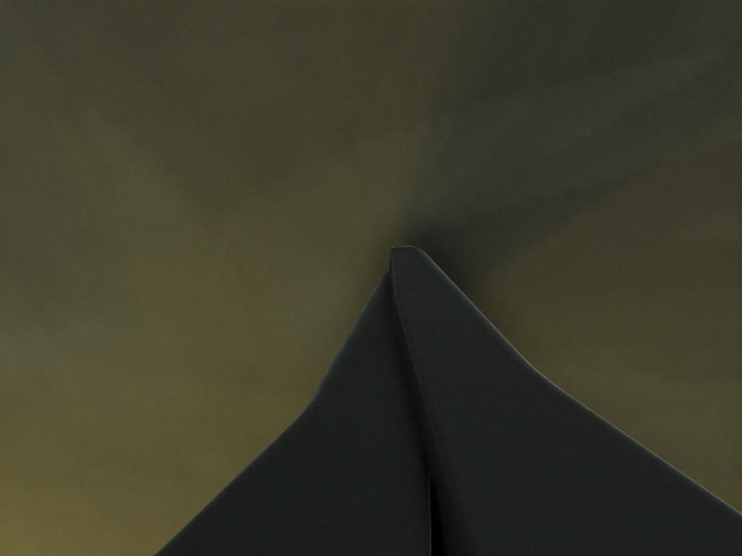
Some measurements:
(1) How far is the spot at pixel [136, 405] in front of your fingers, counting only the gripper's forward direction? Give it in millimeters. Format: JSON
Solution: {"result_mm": 23}
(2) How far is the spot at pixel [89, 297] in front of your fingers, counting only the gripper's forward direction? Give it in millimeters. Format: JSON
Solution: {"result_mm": 21}
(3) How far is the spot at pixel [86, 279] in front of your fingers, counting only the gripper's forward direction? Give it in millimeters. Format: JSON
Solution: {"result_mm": 20}
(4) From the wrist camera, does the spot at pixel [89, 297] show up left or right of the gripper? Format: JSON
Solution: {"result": "left"}
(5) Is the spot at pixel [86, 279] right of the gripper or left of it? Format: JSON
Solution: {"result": "left"}
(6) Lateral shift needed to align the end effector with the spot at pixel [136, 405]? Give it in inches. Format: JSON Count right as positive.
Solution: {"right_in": -1.5}
